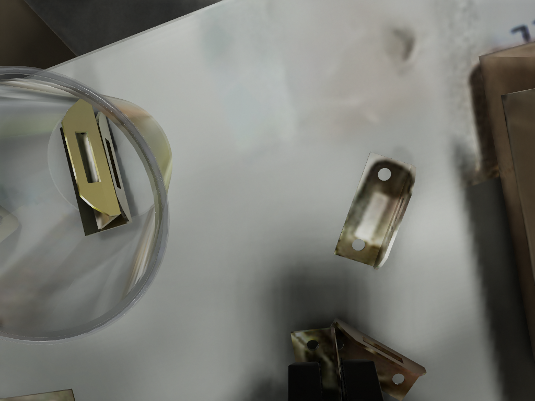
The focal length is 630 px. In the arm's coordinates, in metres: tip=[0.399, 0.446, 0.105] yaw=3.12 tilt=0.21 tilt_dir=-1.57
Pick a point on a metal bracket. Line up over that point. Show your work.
Metal bracket: at (384, 215)
Spot straight below the gripper: (318, 283)
Gap right in the picture ≈ 0.025 m
Gap up in the picture ≈ 0.025 m
Picture right, in the arm's axes = (cos(yaw), sin(yaw)) = (cos(3.12), sin(3.12)) = (-1.000, 0.022)
Picture up, in the arm's axes = (-sin(yaw), cos(yaw)) = (-0.022, -1.000)
Move = gap right · picture right + gap up · picture up = 0.025 · (-1.000, 0.022) + 0.025 · (-0.022, -1.000) = (-0.026, -0.024) m
Target = tip + move = (0.399, 0.446) + (-0.026, -0.024) = (0.373, 0.422) m
Length of the move = √((-0.026)² + (-0.024)²) = 0.035 m
Lined up already (within 0.02 m)? 0.035 ≥ 0.02, so no
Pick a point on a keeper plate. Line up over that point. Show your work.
Keeper plate: at (78, 123)
Spot straight below the gripper: (318, 283)
Gap right in the picture ≈ -0.073 m
Gap up in the picture ≈ 0.067 m
Picture right, in the arm's axes = (cos(yaw), sin(yaw)) = (cos(3.12), sin(3.12)) = (-1.000, 0.022)
Picture up, in the arm's axes = (-sin(yaw), cos(yaw)) = (-0.022, -1.000)
Move = gap right · picture right + gap up · picture up = -0.073 · (-1.000, 0.022) + 0.067 · (-0.022, -1.000) = (0.072, -0.069) m
Target = tip + move = (0.399, 0.446) + (0.072, -0.069) = (0.471, 0.377) m
Length of the move = √(0.072² + (-0.069)²) = 0.100 m
Lined up already (within 0.02 m)? 0.100 ≥ 0.02, so no
